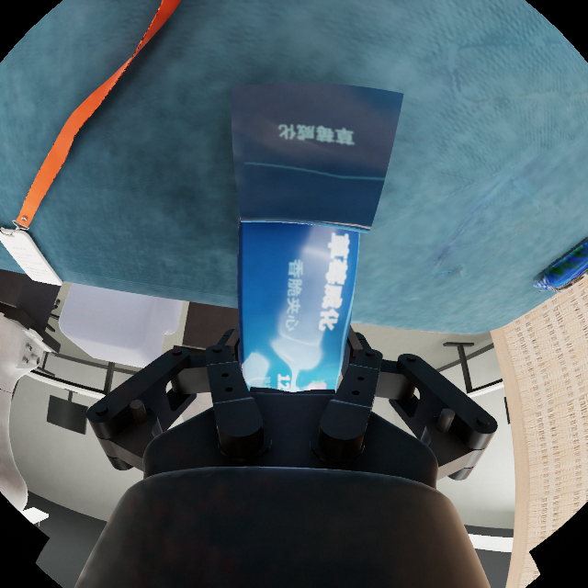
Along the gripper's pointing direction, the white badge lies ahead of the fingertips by 19 mm.
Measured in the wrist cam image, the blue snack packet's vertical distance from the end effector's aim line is 39 mm up.
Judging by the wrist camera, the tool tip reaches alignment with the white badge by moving up.
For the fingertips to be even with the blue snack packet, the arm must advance 56 mm.
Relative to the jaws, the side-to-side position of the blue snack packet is 316 mm right.
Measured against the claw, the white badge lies left.
